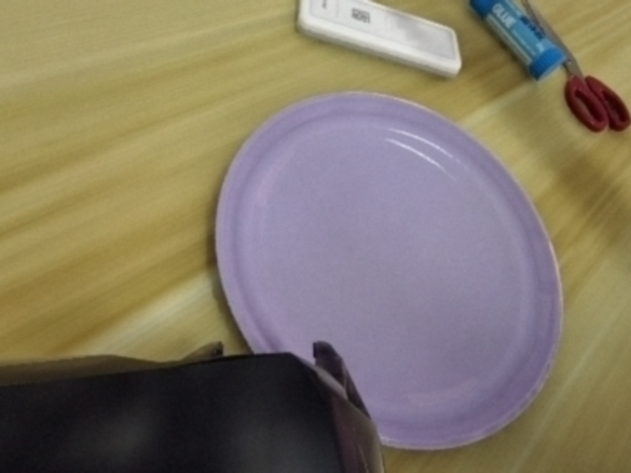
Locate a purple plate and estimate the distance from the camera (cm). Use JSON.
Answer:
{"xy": [478, 290], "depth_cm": 21.5}

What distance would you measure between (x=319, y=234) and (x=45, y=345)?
13.0 centimetres

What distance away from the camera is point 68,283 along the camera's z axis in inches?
6.32

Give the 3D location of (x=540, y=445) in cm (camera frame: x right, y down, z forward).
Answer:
(11.7, 10.9, 19.1)

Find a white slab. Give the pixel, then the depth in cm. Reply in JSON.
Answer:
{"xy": [371, 37], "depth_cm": 26.7}

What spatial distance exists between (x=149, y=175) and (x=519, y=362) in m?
0.216

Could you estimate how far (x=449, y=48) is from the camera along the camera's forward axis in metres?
0.290

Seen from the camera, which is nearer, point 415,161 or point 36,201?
point 36,201

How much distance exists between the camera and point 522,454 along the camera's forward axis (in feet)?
0.611

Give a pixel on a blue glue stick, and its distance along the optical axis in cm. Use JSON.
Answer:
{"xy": [519, 42], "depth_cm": 32.0}

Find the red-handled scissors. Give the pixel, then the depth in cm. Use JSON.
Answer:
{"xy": [596, 102], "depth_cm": 32.8}

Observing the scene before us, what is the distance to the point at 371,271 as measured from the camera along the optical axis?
0.657 ft

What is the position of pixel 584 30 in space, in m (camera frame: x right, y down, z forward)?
(0.293, -0.224, 0.397)

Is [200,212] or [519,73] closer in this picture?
[200,212]

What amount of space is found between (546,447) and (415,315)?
0.313 ft

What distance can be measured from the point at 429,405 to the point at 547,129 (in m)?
0.256

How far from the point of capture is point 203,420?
0.021 meters

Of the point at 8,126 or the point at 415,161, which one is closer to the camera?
the point at 8,126

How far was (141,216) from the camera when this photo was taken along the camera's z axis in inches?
7.12

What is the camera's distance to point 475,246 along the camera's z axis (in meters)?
0.228

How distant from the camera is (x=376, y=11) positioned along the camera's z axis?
28.2 cm
